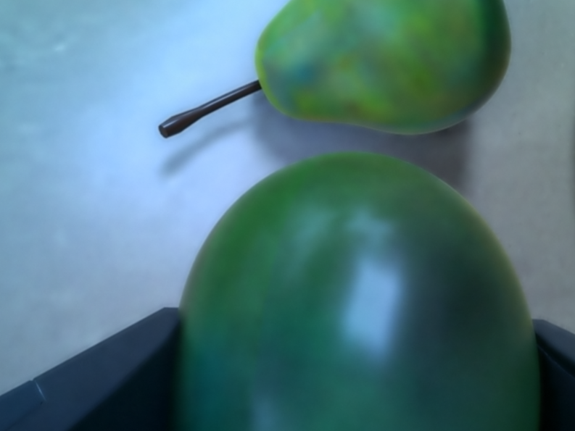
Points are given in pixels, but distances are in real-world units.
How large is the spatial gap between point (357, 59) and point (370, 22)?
0.036ft

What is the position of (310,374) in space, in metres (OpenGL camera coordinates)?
(0.003, -0.019, -0.076)

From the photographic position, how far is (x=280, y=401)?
77 mm

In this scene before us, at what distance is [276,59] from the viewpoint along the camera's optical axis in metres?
0.196

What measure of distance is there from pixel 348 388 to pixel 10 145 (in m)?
0.171

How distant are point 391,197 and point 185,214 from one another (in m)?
0.126

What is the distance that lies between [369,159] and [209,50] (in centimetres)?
14.4

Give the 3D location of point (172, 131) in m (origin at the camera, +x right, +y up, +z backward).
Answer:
(-0.036, 0.027, -0.201)

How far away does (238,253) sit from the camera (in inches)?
3.60

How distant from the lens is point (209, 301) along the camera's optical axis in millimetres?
91

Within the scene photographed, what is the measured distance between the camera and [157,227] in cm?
20.5

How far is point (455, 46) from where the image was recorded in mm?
172

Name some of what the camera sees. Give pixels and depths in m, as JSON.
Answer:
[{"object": "green pear", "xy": [347, 60], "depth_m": 0.182}]

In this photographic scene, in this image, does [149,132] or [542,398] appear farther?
[149,132]

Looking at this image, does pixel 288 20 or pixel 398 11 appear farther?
pixel 288 20

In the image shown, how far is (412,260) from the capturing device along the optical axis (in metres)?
0.083

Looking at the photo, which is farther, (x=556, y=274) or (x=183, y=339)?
(x=556, y=274)

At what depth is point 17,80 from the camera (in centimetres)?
21.7
